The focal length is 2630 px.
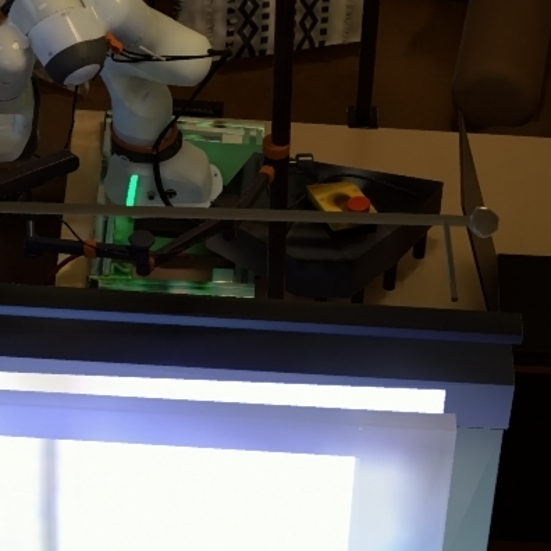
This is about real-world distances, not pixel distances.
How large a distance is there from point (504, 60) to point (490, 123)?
14.7cm

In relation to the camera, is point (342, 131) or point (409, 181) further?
point (342, 131)

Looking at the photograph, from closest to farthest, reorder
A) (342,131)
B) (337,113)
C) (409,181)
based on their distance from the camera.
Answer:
(409,181) < (342,131) < (337,113)

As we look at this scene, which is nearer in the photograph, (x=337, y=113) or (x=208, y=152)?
(x=208, y=152)

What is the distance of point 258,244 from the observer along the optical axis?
4752 mm

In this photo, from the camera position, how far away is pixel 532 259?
4909 mm

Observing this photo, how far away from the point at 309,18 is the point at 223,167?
0.780 meters

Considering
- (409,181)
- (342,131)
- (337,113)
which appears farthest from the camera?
(337,113)

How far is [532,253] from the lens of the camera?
4.978m

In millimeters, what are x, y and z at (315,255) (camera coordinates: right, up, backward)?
(71, 36, -4713)

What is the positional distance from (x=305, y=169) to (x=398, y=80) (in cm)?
130.7

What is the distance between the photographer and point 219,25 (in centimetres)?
569.9

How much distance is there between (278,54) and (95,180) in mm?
827

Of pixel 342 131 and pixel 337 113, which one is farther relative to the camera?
pixel 337 113

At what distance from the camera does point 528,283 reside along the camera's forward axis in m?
4.860

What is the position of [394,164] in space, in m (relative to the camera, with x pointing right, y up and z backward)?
(0.233, 0.217, -5.159)

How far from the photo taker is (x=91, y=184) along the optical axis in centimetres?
507.7

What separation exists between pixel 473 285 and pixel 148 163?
648 mm

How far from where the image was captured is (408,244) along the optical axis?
4.850 metres

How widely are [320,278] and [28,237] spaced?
67.7 centimetres

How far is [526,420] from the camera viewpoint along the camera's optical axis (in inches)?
215.89

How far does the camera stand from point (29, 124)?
469.3 cm

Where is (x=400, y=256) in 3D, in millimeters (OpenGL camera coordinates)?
(229, 35, -4839)
